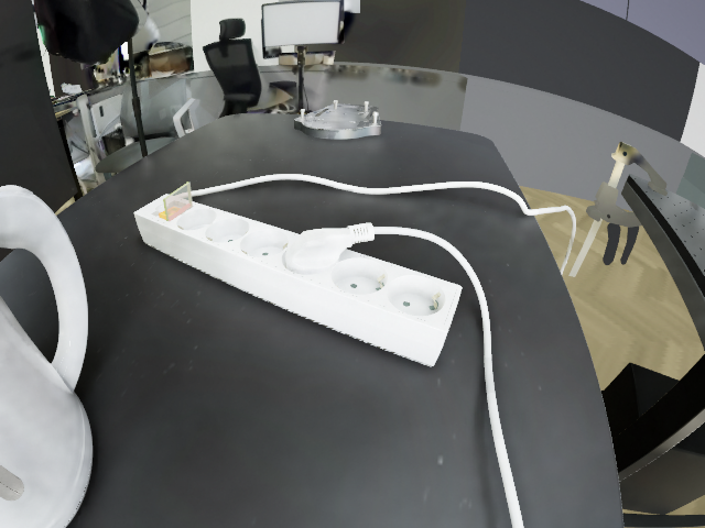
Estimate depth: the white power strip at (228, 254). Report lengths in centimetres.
25.0 cm
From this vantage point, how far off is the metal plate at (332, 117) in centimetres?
68.6 cm
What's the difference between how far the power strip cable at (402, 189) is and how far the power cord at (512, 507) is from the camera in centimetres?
29.8 cm
